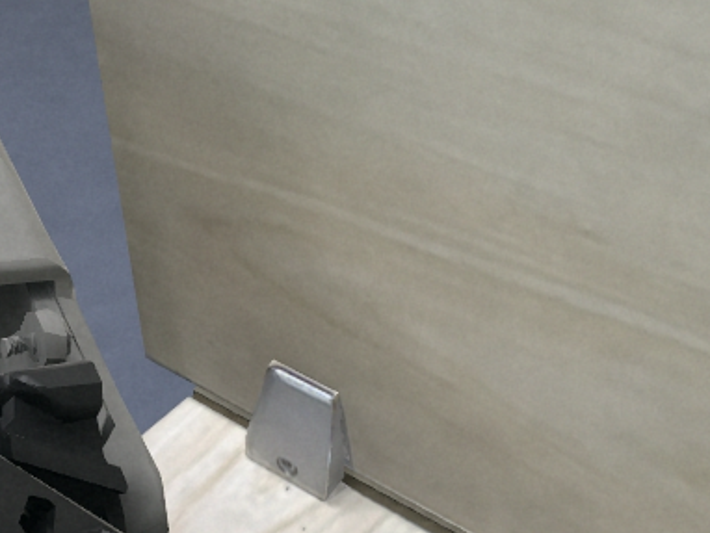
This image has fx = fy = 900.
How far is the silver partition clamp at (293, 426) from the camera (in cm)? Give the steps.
Actual size ≈ 4.4 cm
Edge pixels: (254, 406), (341, 452)
Size in the image = √((341 - 254)² + (452 - 406)²) = 98 px
Distance from the camera = focal length · actual size / size in the image = 900 · 4.4 / 98 = 40.4 cm
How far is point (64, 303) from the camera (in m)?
0.198
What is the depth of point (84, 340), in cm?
19.4
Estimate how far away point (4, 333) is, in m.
0.212
